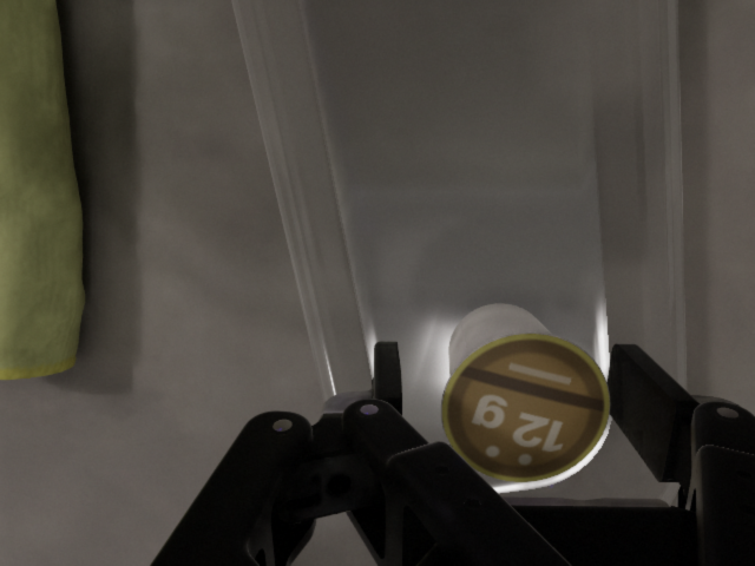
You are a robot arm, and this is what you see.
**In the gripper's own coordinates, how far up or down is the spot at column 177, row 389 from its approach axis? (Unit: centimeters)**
down by 3

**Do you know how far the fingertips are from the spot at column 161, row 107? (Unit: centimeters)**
14

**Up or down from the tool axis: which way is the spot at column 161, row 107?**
up

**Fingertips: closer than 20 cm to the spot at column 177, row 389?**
yes

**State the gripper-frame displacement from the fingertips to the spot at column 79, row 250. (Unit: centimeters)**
left by 14; up by 3; forward by 2

